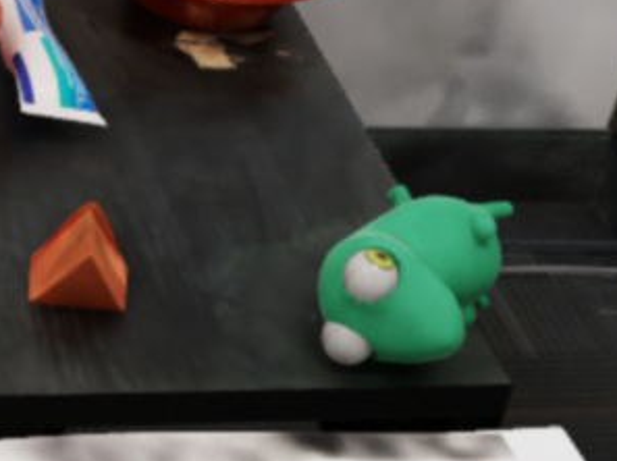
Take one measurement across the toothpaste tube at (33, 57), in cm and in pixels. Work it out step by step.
True size ~ 3.4 cm
Edge pixels: (9, 70), (60, 44)
Apparent size = sqrt((60 - 9)**2 + (70 - 44)**2) = 57 px
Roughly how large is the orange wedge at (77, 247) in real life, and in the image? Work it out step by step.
True size ~ 5.1 cm
Edge pixels: (77, 209), (77, 307)
Apparent size = 307 - 209 = 98 px
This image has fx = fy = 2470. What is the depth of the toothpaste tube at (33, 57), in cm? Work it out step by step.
Distance from the camera = focal length * true size / apparent size = 2470 * 3.4 / 57 = 147.3 cm
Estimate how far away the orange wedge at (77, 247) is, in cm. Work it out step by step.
Distance from the camera = focal length * true size / apparent size = 2470 * 5.1 / 98 = 128.5 cm
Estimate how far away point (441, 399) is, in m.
1.287
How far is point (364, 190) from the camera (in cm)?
143.1
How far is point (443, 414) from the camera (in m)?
1.294
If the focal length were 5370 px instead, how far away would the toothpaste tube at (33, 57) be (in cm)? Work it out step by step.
Distance from the camera = focal length * true size / apparent size = 5370 * 3.4 / 57 = 320.3 cm
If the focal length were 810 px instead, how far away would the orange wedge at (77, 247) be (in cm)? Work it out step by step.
Distance from the camera = focal length * true size / apparent size = 810 * 5.1 / 98 = 42.2 cm
